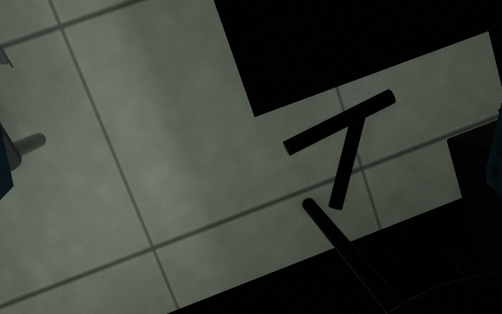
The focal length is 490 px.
How much should the hand move in the plane at right angles to the fingers to point right at the surface at <490, 313>, in cm? Round it.

21 centimetres to the right and 27 centimetres down

How big a vertical shift, in the gripper frame, aims the gripper at the surface at <472, 313>, in cm? Round it.

27 centimetres down

How far is the surface at <395, 309> from where the fingertips are, in cm? Round it.

roughly 43 centimetres

How far forward until the jaws are level with the surface at <490, 313>, in cm? Round it.

roughly 25 centimetres

